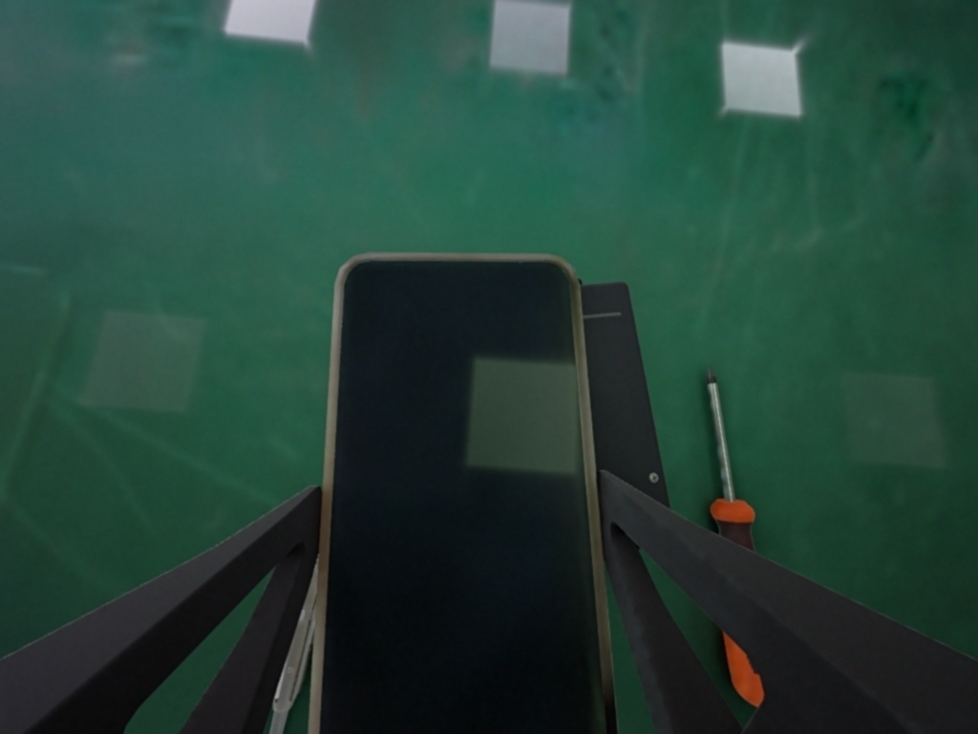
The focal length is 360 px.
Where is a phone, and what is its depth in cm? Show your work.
Pixel: (469, 470)
Opposite edges: (322, 493), (597, 493)
Apparent span = 597 − 322 = 275 px
Physical span ≈ 8.0 cm
Depth = focal length × physical span / apparent span = 360 × 8.0 / 275 = 10.5 cm
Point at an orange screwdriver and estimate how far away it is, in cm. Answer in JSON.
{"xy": [728, 516], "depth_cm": 18.4}
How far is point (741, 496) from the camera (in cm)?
20.3
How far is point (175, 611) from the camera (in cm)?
5.4
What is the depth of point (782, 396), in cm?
21.5
